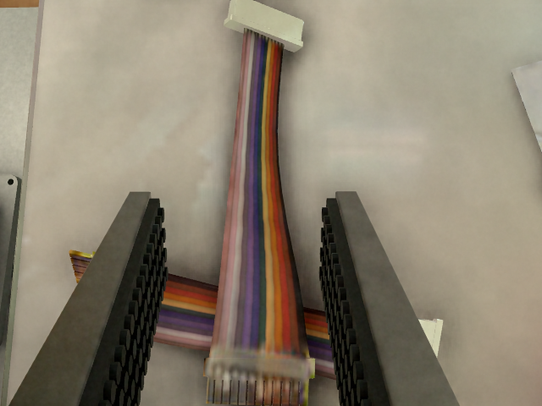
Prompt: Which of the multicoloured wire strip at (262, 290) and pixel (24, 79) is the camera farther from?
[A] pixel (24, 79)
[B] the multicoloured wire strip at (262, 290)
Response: A

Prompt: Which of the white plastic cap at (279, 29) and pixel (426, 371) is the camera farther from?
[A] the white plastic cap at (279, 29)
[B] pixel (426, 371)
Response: A

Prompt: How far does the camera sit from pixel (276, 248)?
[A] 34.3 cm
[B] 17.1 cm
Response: B

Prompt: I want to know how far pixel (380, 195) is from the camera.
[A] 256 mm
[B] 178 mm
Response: B

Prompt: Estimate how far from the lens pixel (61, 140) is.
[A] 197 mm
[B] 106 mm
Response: A

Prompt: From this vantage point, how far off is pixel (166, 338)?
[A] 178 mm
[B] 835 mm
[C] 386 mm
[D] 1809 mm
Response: A

